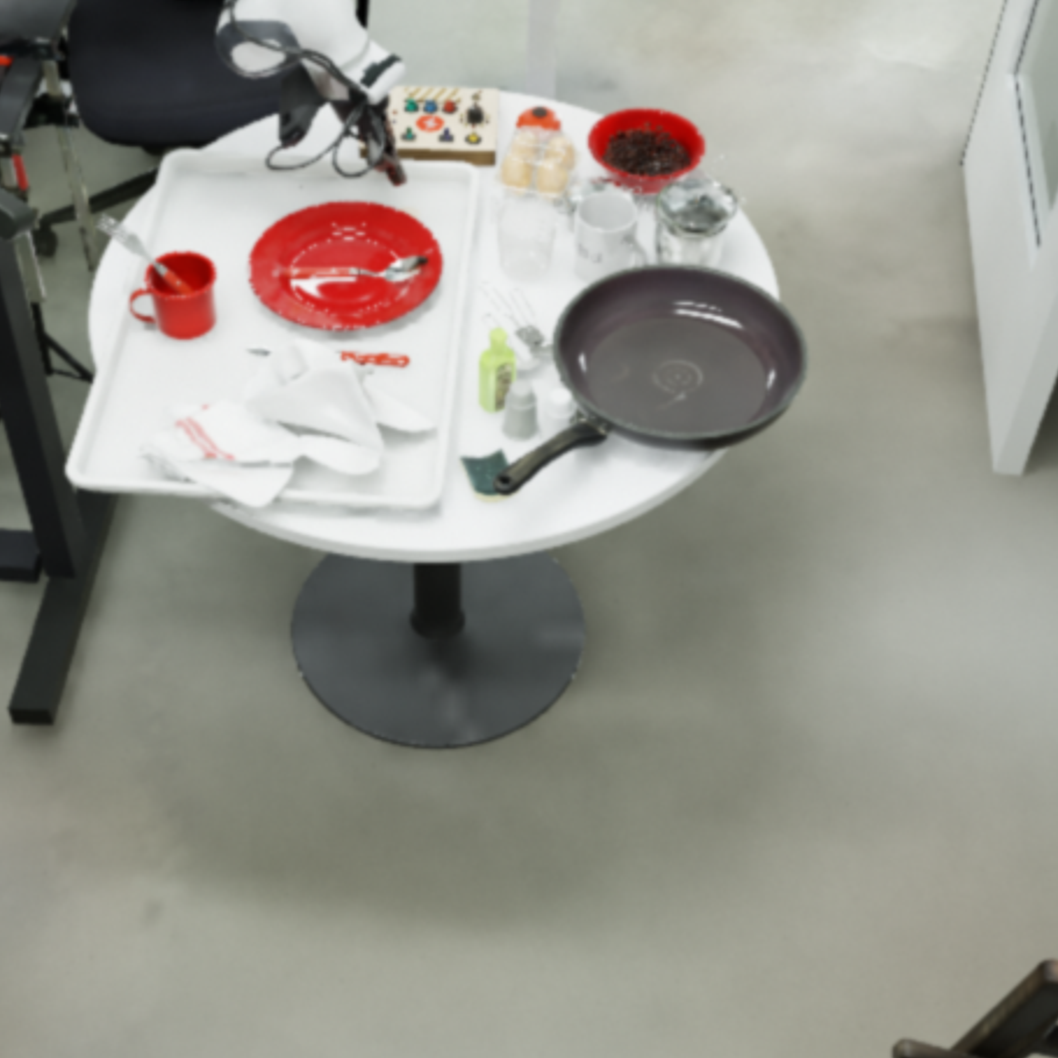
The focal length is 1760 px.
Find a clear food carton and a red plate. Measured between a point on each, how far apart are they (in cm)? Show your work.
Clear food carton: at (547, 156), depth ≈ 239.8 cm
Red plate: at (366, 226), depth ≈ 238.7 cm
Difference in the image plane ≈ 26.6 cm
Depth difference = 239.8 − 238.7 = 1.1 cm
Total distance = √(difference in the image plane² + depth difference²) = √(26.6² + 1.1²) = 26.6 cm
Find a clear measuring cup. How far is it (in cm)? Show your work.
Pixel: (512, 222)
Opposite edges: (524, 197), (524, 280)
Apparent size = 280 − 197 = 83 px
Actual size ≈ 11.0 cm
Depth = focal length × actual size ÷ apparent size = 1760 × 11.0 ÷ 83 = 233.3 cm
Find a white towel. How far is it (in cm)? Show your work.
Pixel: (301, 366)
Opposite edges: (303, 453), (371, 364)
Apparent size = √((371 − 303)² + (453 − 364)²) = 112 px
Actual size ≈ 13.2 cm
Depth = focal length × actual size ÷ apparent size = 1760 × 13.2 ÷ 112 = 207.4 cm
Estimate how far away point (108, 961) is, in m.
2.494
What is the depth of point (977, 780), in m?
2.679
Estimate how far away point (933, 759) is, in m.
2.705
